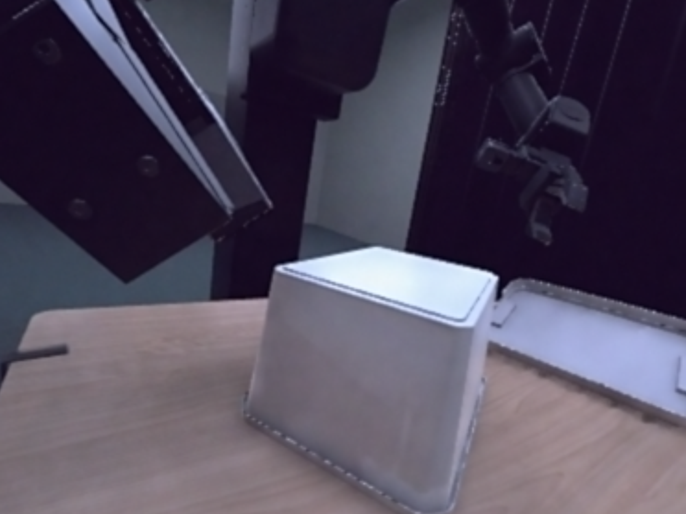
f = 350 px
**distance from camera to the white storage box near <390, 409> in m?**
0.219

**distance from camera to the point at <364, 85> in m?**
0.565

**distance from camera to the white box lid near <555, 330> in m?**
0.519

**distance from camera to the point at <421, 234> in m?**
1.827

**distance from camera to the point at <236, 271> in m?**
0.694

